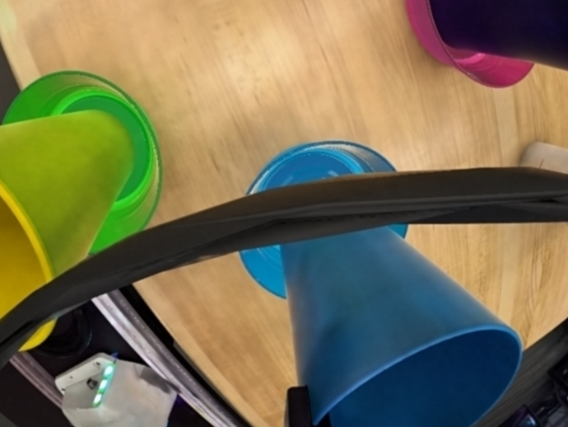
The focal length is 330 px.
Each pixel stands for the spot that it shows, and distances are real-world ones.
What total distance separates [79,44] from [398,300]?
0.807ft

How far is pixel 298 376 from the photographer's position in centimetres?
11.7

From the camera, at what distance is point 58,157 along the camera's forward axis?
109mm

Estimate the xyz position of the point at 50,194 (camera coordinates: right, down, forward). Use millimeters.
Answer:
(-79, -6, 94)

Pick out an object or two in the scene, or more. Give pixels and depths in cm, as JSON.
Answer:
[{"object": "yellow-green tumbler", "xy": [57, 198], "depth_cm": 9.8}]

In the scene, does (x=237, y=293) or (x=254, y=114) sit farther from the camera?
(x=237, y=293)

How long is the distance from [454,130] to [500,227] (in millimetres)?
133

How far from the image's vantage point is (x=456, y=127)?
0.834ft

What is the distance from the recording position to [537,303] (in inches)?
15.32

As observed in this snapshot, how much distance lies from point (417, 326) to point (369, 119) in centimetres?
18.6

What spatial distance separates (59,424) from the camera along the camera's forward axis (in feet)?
1.68

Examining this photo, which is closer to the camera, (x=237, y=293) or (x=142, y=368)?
(x=237, y=293)

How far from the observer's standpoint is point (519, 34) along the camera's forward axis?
0.13 metres

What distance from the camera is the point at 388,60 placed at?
22.4 centimetres

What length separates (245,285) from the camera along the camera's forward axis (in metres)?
0.28

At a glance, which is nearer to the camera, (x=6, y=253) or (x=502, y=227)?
(x=6, y=253)

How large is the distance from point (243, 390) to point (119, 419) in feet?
0.61

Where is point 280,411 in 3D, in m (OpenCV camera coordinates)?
(-0.001, 0.255, 0.379)
